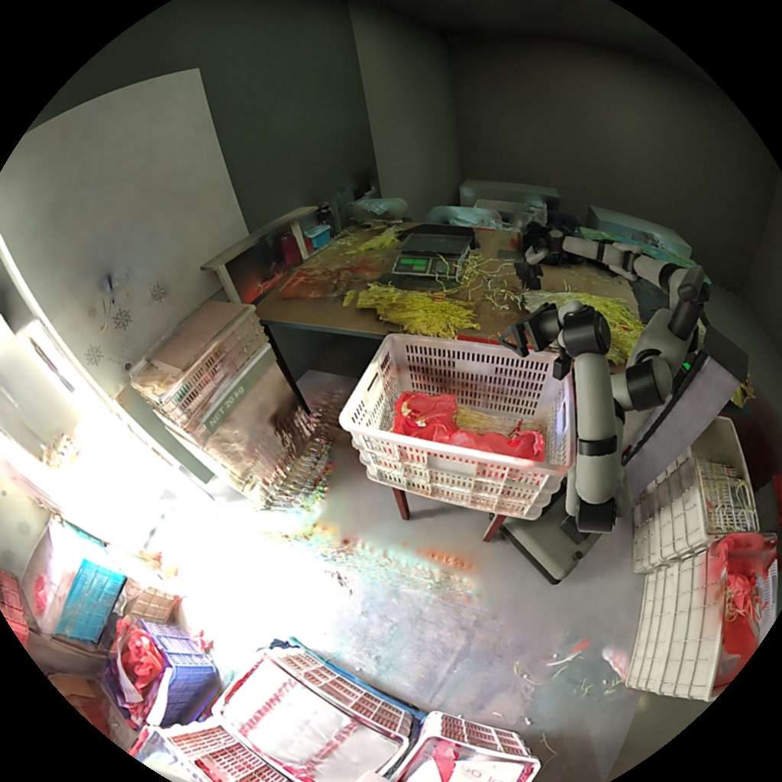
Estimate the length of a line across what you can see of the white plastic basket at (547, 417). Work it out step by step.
Actual span ≈ 52.4 cm
Edges: (447, 502), (473, 342)
Apparent span = √((473 − 447)² + (502 − 342)²) = 162 px
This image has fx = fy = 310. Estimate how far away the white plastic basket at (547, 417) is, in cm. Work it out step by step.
Distance = focal length × actual span / apparent span = 310 × 52.4 / 162 = 100.3 cm
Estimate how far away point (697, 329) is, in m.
0.492
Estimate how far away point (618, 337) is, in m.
0.916
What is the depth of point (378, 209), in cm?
185.3
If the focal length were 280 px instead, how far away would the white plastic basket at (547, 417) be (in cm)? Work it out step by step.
Distance = focal length × actual span / apparent span = 280 × 52.4 / 162 = 90.6 cm
